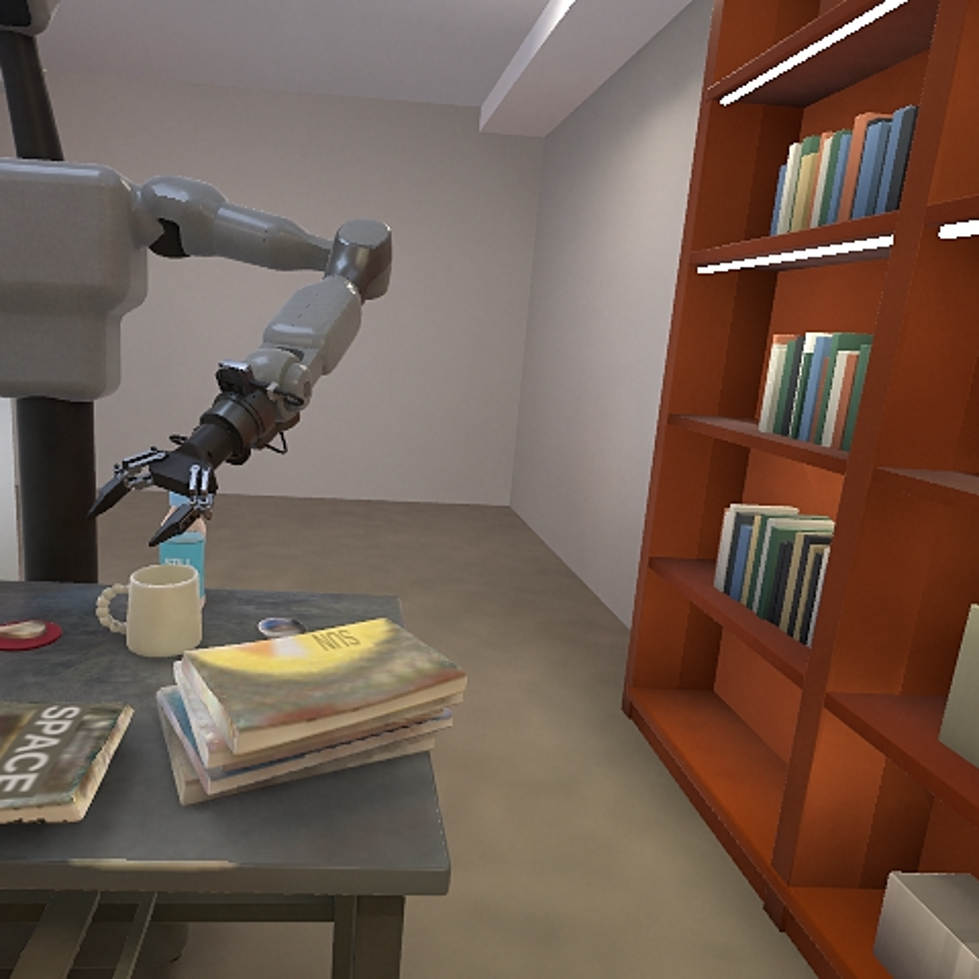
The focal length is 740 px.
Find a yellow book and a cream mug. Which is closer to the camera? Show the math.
Yellow book: at (276, 706), depth ~ 55.7 cm
Cream mug: at (164, 608), depth ~ 85.8 cm
Depths: 55.7 < 85.8
Closer: yellow book
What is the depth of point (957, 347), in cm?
125.8
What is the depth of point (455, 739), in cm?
213.7
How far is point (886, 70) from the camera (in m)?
1.678
